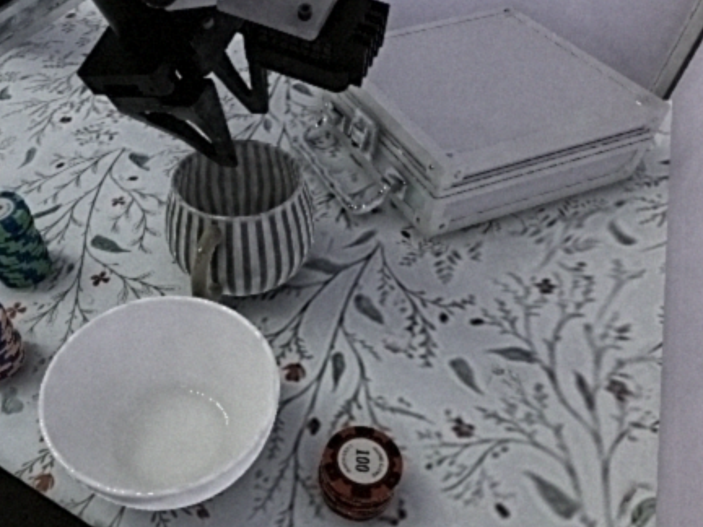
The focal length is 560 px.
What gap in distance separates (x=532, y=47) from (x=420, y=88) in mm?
124

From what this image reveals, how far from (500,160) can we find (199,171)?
0.697 ft

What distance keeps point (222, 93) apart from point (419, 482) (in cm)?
44.3

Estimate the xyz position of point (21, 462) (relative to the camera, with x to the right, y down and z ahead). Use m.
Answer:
(-0.191, 0.114, 0.283)

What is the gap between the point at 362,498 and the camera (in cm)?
26.4

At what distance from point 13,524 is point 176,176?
0.23 m

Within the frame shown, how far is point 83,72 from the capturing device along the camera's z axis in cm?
29.9

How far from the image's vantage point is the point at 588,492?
31.9 cm

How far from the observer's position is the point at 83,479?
22.4 centimetres

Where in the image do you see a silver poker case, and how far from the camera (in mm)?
(449, 139), 441 mm

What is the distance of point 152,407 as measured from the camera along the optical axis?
315 millimetres

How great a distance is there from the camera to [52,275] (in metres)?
0.39

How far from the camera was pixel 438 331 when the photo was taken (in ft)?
1.28

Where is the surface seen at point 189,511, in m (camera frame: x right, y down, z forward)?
(-0.088, 0.135, 0.277)

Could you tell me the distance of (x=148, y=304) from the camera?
1.004 feet

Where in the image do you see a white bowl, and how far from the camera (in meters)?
(187, 430), 0.307 meters
